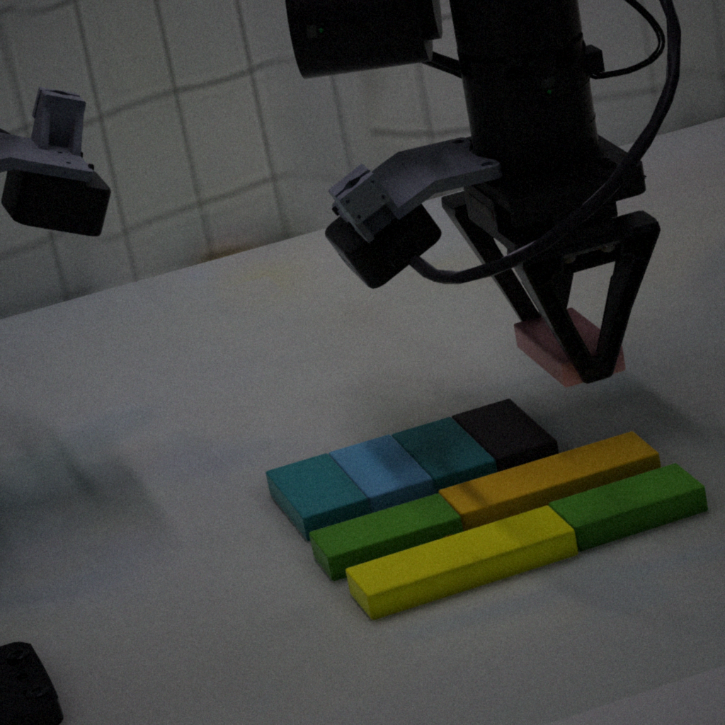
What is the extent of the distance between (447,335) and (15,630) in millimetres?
332

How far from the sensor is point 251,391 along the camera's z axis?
4.889ft

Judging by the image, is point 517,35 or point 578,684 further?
point 517,35

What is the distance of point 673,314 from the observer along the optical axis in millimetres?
1482

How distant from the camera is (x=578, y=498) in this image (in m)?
1.269

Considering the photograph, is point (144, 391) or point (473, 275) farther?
point (144, 391)

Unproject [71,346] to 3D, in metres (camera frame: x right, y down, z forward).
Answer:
(-0.161, -0.009, 1.600)

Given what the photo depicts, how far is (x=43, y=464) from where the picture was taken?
57.12 inches

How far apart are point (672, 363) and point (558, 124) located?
18.3 centimetres

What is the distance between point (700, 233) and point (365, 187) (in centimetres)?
36.3

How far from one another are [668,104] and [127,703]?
1.088 feet

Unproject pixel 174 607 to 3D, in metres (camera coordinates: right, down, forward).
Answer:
(-0.083, 0.108, 1.271)

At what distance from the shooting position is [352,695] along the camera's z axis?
1167 mm

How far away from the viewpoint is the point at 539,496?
1.287 meters

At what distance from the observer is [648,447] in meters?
1.305

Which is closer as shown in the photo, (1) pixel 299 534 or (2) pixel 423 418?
(1) pixel 299 534

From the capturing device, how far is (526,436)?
134.2cm
